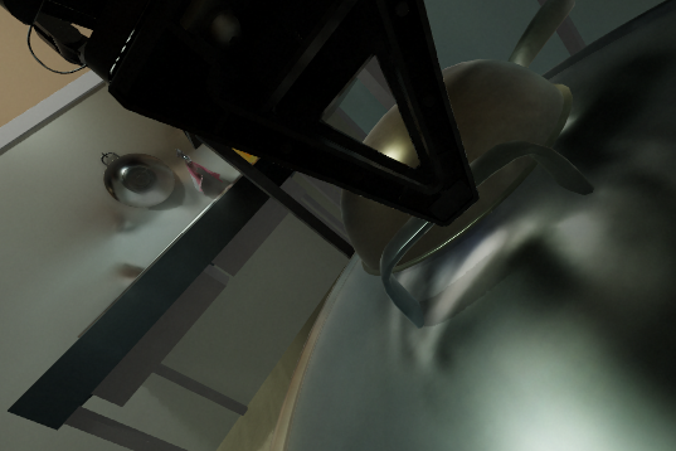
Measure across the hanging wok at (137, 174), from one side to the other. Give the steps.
True span ≈ 27.4 cm
Opposite edges: (136, 207), (138, 153)
Span in the image = √((138 − 136)² + (207 − 153)²) = 54 px
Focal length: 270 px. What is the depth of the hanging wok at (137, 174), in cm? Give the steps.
Depth = focal length × true span ÷ span in the image = 270 × 27.4 ÷ 54 = 137.0 cm
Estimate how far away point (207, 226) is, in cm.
103.1
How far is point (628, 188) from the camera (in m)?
0.096
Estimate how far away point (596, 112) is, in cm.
13.9
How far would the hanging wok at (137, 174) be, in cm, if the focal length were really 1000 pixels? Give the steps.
Depth = focal length × true span ÷ span in the image = 1000 × 27.4 ÷ 54 = 507.4 cm
